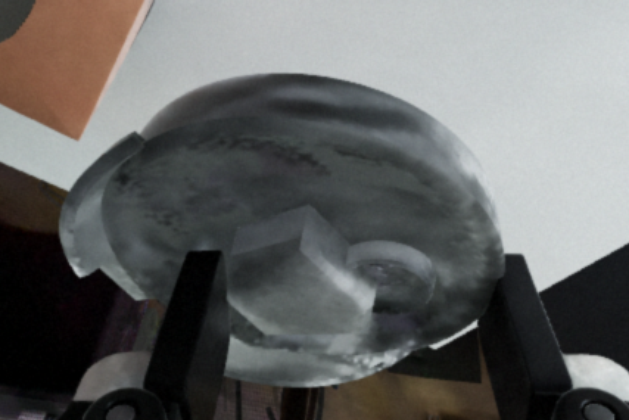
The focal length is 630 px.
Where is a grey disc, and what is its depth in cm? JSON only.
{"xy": [371, 204], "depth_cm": 11.9}
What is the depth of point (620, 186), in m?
0.493
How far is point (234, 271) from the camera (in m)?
0.125
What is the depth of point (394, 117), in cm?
10.6
